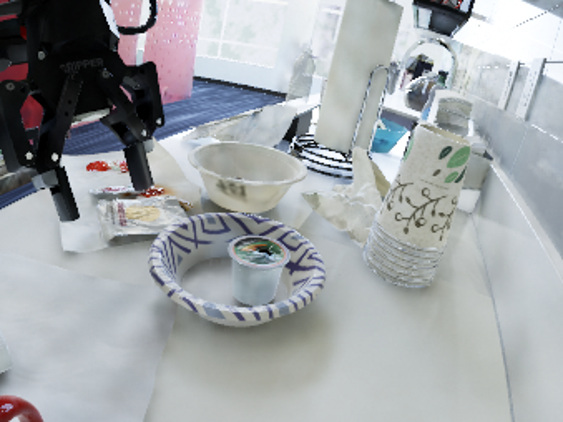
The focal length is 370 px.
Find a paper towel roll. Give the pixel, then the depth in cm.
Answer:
[366,42], 56.4 cm

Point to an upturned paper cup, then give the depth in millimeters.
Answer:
(407, 206), 355 millimeters

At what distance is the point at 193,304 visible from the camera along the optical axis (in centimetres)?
24.9

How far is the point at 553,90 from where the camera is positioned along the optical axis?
0.40m

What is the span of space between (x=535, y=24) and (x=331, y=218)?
0.56 m

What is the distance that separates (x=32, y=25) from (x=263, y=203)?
32.0 centimetres

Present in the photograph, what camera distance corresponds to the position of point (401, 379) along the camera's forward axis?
261 millimetres

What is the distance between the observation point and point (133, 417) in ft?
0.63

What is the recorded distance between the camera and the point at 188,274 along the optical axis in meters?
0.33

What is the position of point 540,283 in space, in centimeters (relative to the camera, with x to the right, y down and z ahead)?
(24.0, 6.1, 28.2)

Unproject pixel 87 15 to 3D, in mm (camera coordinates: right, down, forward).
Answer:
(-132, -136, 208)

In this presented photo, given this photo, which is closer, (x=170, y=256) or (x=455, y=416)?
(x=455, y=416)

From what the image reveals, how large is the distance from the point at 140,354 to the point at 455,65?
154.1 centimetres

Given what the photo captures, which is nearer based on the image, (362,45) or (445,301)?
(445,301)

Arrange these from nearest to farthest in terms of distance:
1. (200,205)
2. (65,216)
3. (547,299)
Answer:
1. (65,216)
2. (547,299)
3. (200,205)

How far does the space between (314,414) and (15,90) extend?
0.944 ft

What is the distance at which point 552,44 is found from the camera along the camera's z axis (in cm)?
43.3

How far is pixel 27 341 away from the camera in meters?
0.22

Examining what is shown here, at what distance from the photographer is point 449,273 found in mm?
424
